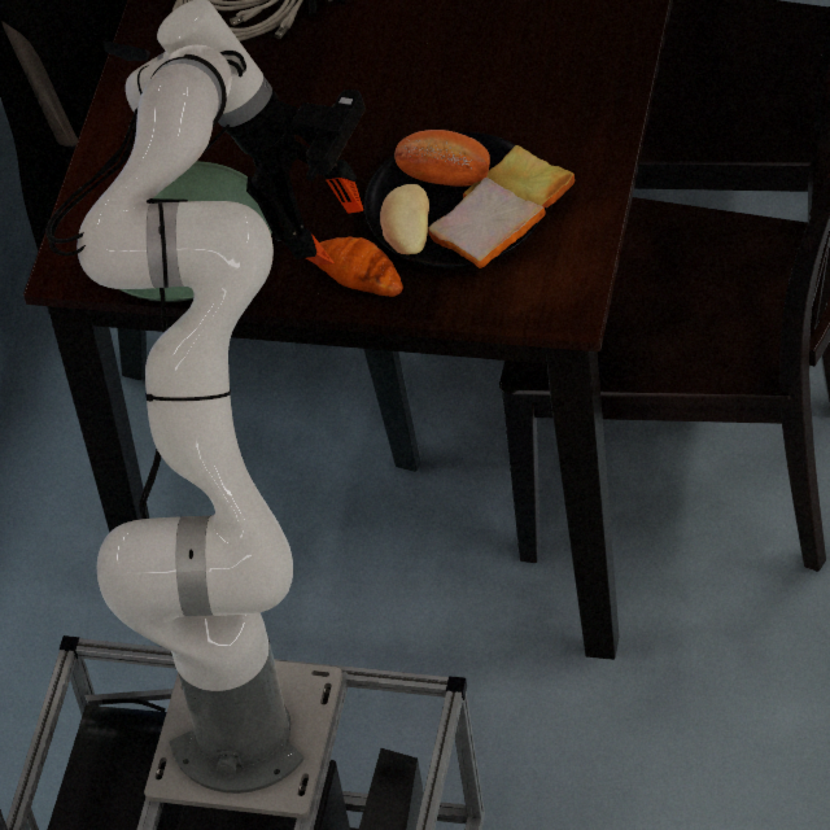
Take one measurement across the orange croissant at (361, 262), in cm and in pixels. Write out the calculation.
Physical size ≈ 6.8 cm
Endpoints: (355, 289), (367, 240)
Apparent size = √((367 − 355)² + (289 − 240)²) = 50 px
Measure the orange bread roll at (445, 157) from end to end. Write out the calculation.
Physical size ≈ 13.7 cm
Endpoints: (395, 149), (488, 165)
Apparent size = √((488 − 395)² + (165 − 149)²) = 94 px
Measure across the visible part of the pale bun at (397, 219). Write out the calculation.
Physical size ≈ 6.4 cm
Endpoints: (380, 219), (427, 219)
Apparent size = 427 − 380 = 47 px
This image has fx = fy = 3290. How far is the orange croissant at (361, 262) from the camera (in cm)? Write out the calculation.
Depth = focal length × physical size / apparent size = 3290 × 6.8 / 50 = 447.4 cm
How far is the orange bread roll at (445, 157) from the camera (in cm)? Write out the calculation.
Depth = focal length × physical size / apparent size = 3290 × 13.7 / 94 = 479.5 cm
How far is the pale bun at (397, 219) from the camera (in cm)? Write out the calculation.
Depth = focal length × physical size / apparent size = 3290 × 6.4 / 47 = 448.0 cm
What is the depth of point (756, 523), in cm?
510.2
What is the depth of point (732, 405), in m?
4.746
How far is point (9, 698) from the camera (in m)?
5.027
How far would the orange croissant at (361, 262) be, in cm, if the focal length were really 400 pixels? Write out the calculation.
Depth = focal length × physical size / apparent size = 400 × 6.8 / 50 = 54.4 cm
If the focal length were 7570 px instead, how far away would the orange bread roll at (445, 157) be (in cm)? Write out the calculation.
Depth = focal length × physical size / apparent size = 7570 × 13.7 / 94 = 1103.3 cm
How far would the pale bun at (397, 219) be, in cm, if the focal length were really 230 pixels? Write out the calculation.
Depth = focal length × physical size / apparent size = 230 × 6.4 / 47 = 31.3 cm
